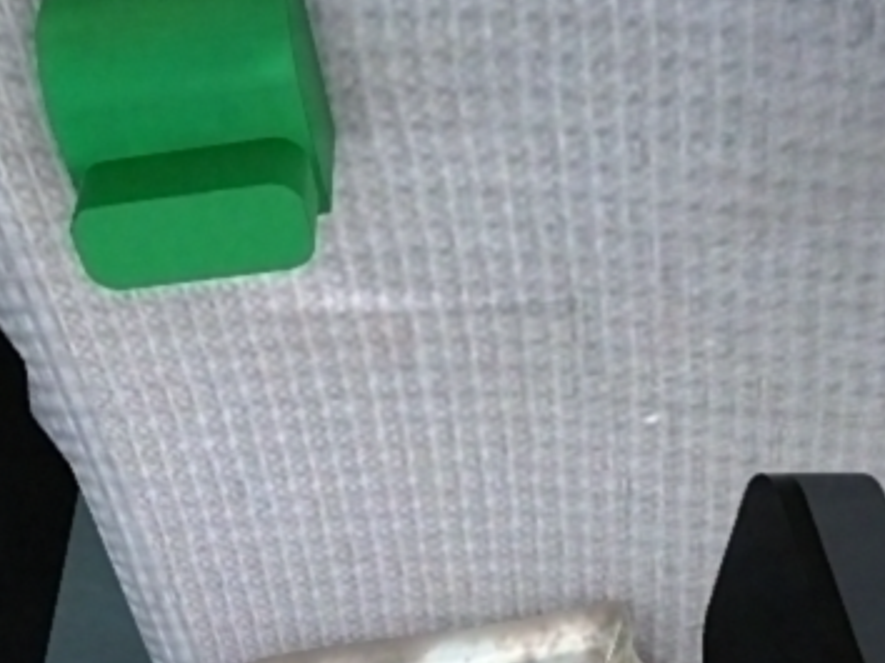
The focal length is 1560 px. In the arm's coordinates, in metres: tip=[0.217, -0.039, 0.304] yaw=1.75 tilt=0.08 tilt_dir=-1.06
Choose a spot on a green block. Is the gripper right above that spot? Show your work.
Green block: at (176, 158)
Going straight down, the gripper lands: above the image
Gap right in the image: about -0.026 m
Gap up in the image: about -0.148 m
Image right, in the arm's axes = (cos(yaw), sin(yaw)) = (cos(1.75), sin(1.75)) = (-0.178, 0.984)
Image up, in the arm's axes = (-sin(yaw), cos(yaw)) = (-0.984, -0.178)
Move = gap right * image right + gap up * image up = -0.026 * (-0.178, 0.984) + (-0.148) * (-0.984, -0.178) = (0.150, 0.001) m
Target = tip + move = (0.217, -0.039) + (0.150, 0.001) = (0.367, -0.038) m
Length of the move = sqrt(0.150^2 + 0.001^2) = 0.150 m
Lined up (within 0.02 m)? 0.150 >= 0.02, so no
